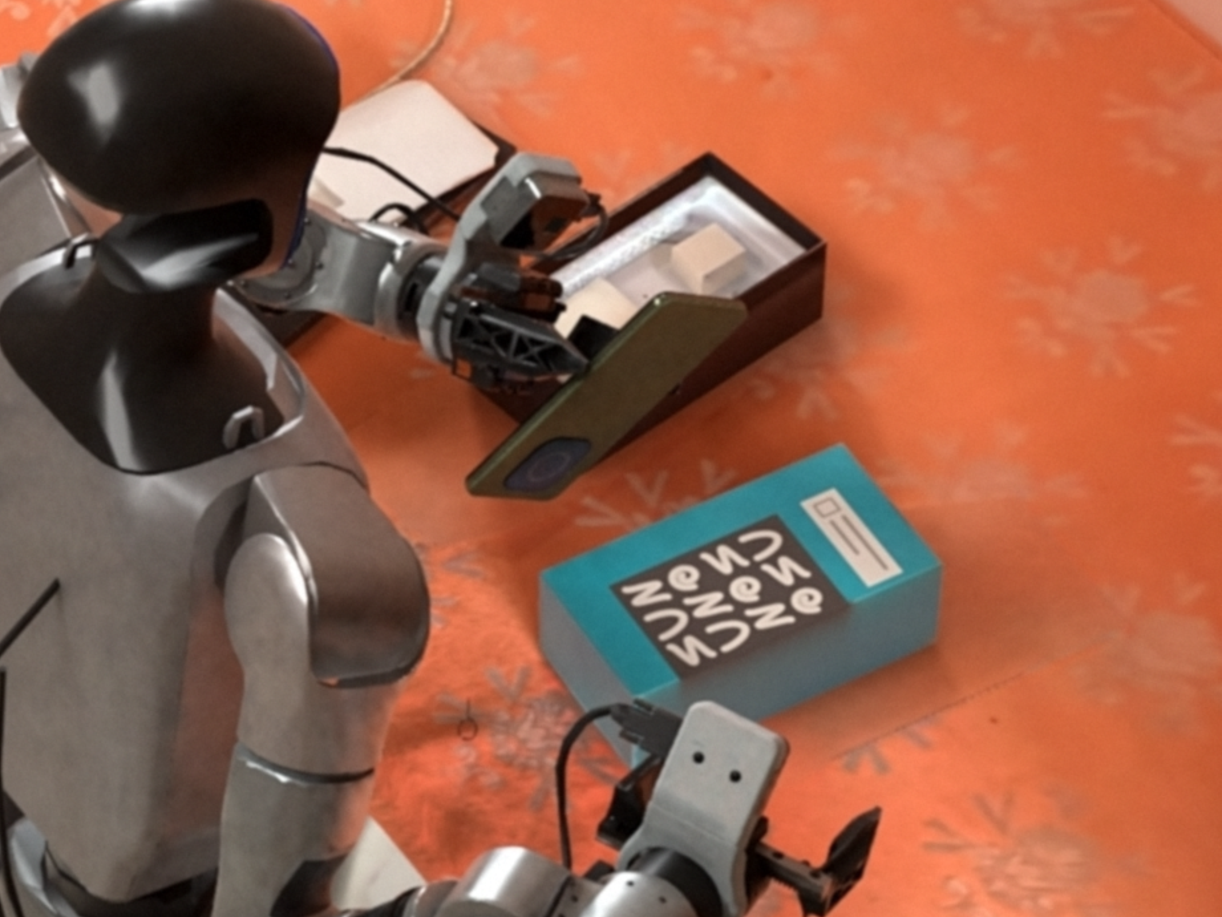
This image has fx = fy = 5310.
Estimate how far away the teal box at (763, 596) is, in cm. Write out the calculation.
Physical span ≈ 20.1 cm
Edge pixels: (563, 683), (917, 531)
Apparent span = √((917 - 563)² + (683 - 531)²) = 385 px
Depth = focal length × physical span / apparent span = 5310 × 20.1 / 385 = 277.2 cm
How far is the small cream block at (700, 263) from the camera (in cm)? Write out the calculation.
Physical span ≈ 3.8 cm
Edge pixels: (678, 278), (737, 241)
Apparent span = √((737 - 678)² + (278 - 241)²) = 70 px
Depth = focal length × physical span / apparent span = 5310 × 3.8 / 70 = 288.3 cm
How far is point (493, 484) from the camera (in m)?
2.71
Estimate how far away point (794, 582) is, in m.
2.74
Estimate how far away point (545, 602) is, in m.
2.75
